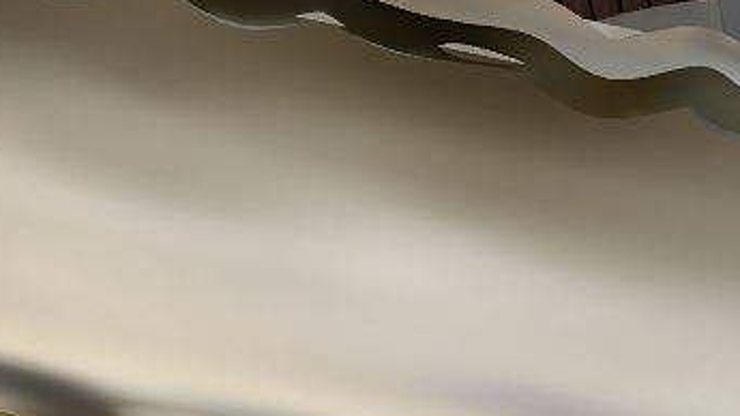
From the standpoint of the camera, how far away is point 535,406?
176mm

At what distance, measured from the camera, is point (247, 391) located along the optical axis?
0.198 meters

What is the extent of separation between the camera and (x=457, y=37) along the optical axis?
0.093 m

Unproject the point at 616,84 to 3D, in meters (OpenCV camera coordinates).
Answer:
(0.018, -0.009, 0.092)

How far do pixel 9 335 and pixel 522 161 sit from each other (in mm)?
113

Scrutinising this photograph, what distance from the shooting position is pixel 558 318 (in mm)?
142

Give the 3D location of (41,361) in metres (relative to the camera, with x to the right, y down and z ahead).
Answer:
(-0.054, 0.025, 0.206)

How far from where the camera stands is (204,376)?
195 mm

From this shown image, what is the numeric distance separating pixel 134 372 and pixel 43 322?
22 mm

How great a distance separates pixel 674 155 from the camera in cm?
10.2

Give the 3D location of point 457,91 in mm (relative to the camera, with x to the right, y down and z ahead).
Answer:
(7, -9, 99)

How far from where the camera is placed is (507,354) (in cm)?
15.7

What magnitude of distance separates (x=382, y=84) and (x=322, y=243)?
3.7cm

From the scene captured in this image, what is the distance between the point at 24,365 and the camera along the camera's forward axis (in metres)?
0.211

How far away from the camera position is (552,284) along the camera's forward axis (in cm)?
13.2
